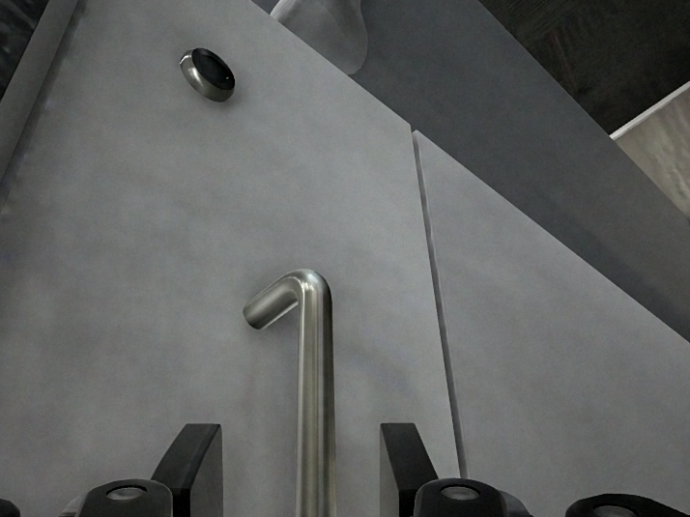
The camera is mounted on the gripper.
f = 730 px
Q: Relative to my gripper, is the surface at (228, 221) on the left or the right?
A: left
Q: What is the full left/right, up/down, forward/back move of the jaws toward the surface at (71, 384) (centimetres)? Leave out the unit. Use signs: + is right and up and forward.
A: (-5.2, 1.3, 2.1)
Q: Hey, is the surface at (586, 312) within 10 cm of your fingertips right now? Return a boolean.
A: false
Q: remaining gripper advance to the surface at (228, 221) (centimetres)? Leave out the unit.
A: 9.2
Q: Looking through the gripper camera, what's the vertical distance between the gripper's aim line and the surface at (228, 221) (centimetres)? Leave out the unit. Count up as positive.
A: 4.9
